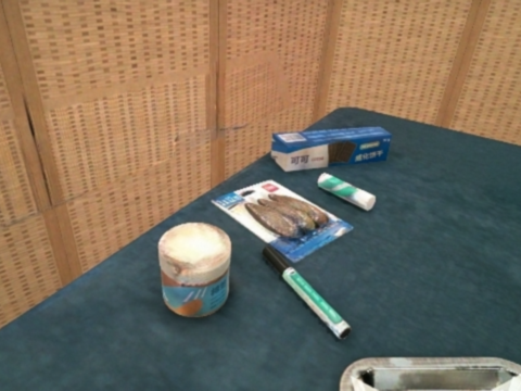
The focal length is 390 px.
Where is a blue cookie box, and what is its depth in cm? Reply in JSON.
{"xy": [360, 143], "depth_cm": 71.8}
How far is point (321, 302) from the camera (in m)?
0.41
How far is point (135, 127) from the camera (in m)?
1.00
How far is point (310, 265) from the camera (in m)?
0.49
